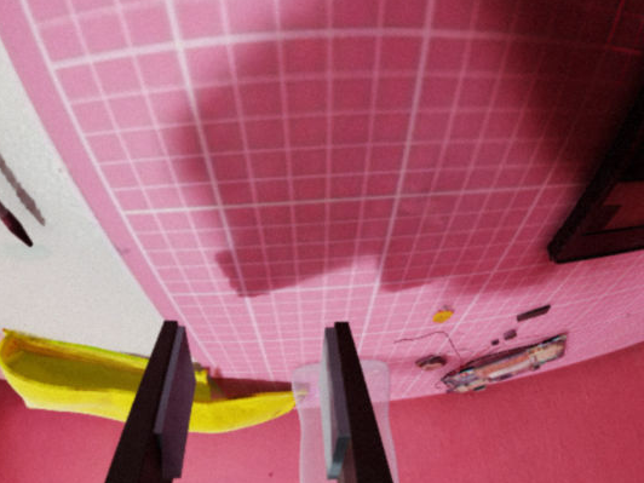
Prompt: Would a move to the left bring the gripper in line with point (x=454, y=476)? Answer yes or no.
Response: No

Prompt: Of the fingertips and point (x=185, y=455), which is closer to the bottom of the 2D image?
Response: Point (x=185, y=455)

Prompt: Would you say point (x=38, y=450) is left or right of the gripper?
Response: Left

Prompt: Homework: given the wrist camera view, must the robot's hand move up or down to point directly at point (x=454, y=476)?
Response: Down

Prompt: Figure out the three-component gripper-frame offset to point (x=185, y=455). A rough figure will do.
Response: 7 cm left, then 23 cm down, then 7 cm forward

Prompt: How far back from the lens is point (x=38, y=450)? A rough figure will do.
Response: 30 cm

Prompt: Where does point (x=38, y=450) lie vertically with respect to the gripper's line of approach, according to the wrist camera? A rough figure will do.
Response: 25 cm down

